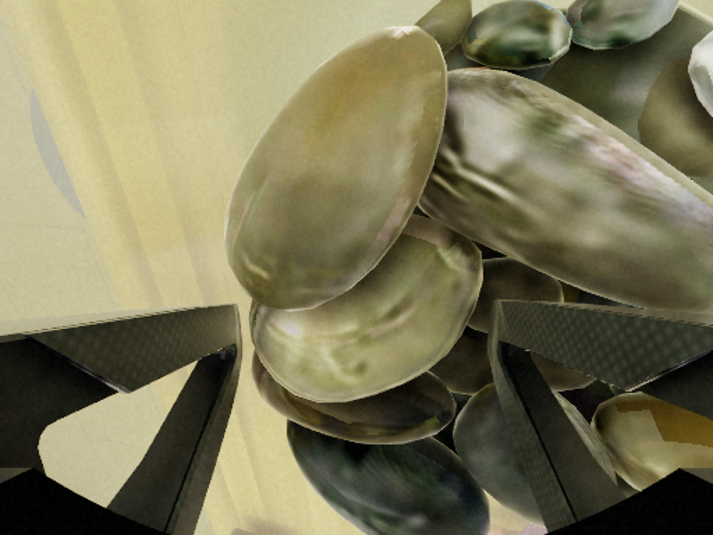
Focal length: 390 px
Where do I need to move, side to side and up and down, to be pointing at the dark green pebble located at 493,45? Answer in a sentence.
Move 2.6 cm to the right and 6.4 cm up to align with the dark green pebble located at 493,45.
Give the fingertip-relative position of the surface at 482,346, gripper frame. Reply in plain English.
Should be 3.7 cm to the right, 1.7 cm down and 2.4 cm forward.
Which way is the surface at 488,257 from the gripper, left or right? Tell me briefly.
Right.
Report the distance the dark green pebble located at 493,45 lies ahead of the fingertips along the gripper's heading. Tell me briefly.
Close to 0.8 cm.
how much up/down does the arm need to go, in the gripper's frame, to face the surface at 605,112 straight on
Tell me briefly.
Roughly 5.1 cm up.
Looking at the image, how far left or right of the fingertips is the surface at 605,112? Tell me briefly.
Approximately 5.3 cm to the right.
